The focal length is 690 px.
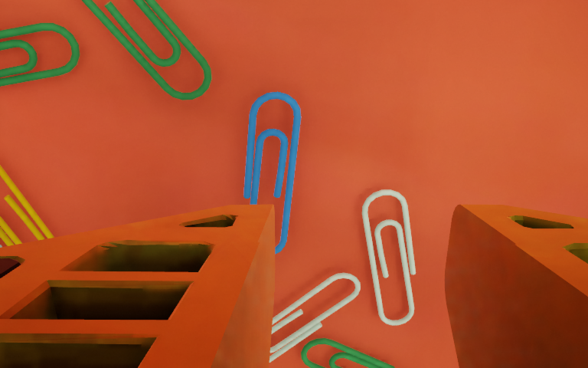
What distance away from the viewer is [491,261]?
0.237ft

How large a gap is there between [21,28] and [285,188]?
0.172ft

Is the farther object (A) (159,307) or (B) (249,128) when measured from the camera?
(B) (249,128)

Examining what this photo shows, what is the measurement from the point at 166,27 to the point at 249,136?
0.077 feet

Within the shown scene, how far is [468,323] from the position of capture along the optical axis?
81 millimetres

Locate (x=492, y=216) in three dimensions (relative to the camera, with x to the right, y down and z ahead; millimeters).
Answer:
(22, 4, 77)

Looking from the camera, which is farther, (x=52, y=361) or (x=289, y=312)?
(x=289, y=312)

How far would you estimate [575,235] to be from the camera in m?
0.068

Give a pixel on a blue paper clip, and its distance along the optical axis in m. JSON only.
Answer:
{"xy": [292, 158], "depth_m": 0.124}

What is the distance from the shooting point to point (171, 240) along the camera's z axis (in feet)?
0.218

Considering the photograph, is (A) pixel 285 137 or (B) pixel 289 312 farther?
(B) pixel 289 312

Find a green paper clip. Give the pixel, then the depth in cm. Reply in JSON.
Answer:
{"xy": [175, 49], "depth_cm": 11.2}

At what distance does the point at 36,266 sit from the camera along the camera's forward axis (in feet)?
0.188

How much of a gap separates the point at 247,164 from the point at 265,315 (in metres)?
0.050

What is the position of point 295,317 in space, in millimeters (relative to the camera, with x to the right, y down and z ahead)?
(0, 28, 144)

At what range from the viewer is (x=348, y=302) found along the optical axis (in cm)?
14.3

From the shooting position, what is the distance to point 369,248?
13.7cm

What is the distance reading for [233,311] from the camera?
4.7cm

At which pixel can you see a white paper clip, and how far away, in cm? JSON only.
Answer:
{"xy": [377, 234], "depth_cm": 13.5}

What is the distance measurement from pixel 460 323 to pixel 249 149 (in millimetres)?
53

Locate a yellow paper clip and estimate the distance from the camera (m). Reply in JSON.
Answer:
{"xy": [44, 229], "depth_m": 0.130}
